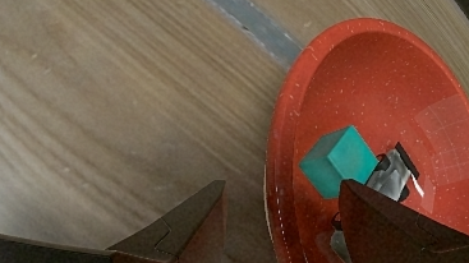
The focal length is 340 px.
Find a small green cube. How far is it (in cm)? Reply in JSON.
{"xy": [336, 151], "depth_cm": 15.2}
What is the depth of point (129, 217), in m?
0.132
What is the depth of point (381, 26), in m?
0.150
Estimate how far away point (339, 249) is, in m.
0.162
